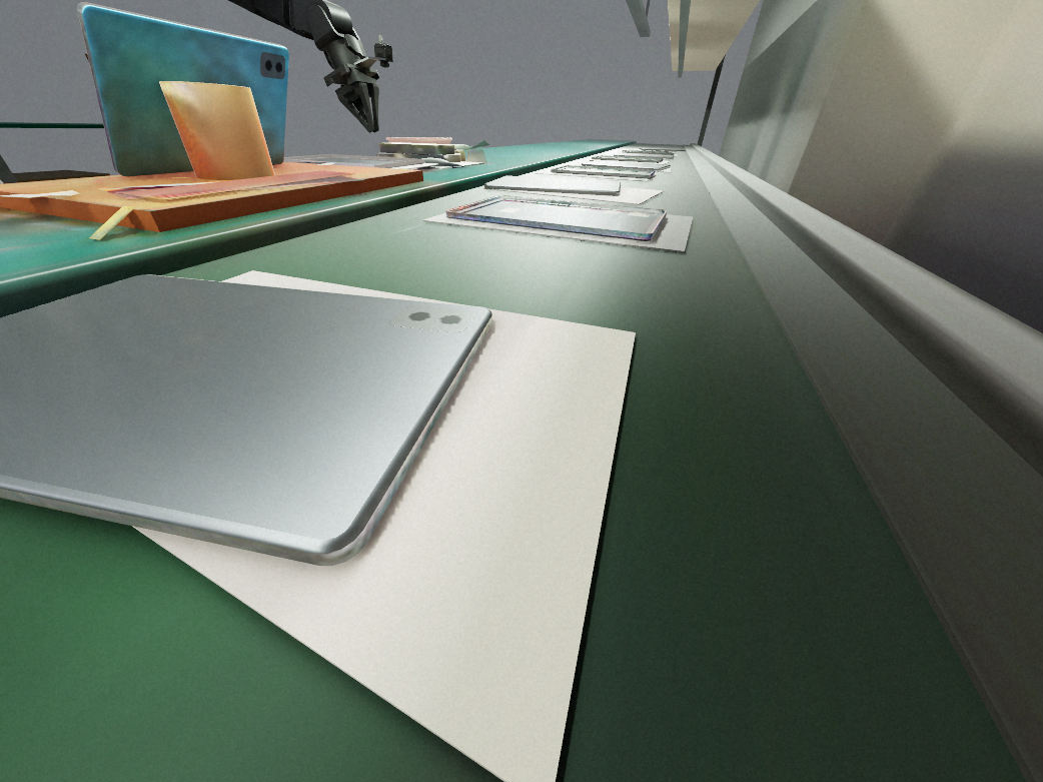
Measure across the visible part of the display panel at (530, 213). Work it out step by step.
Actual size ≈ 26.4 cm
Opposite edges: (455, 207), (659, 225)
Size in pixels = √((659 − 455)² + (225 − 207)²) = 205 px
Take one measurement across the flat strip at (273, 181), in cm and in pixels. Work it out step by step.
Actual size ≈ 26.2 cm
Opposite edges: (141, 196), (351, 173)
Size in pixels = √((351 − 141)² + (196 − 173)²) = 211 px
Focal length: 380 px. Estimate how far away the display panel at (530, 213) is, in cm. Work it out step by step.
Distance from the camera = focal length × actual size / size in pixels = 380 × 26.4 / 205 = 48.9 cm
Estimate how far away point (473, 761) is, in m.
0.07
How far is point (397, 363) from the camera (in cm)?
17.2
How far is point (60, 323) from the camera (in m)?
0.20
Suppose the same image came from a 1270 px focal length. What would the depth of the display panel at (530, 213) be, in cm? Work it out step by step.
Distance from the camera = focal length × actual size / size in pixels = 1270 × 26.4 / 205 = 163.6 cm
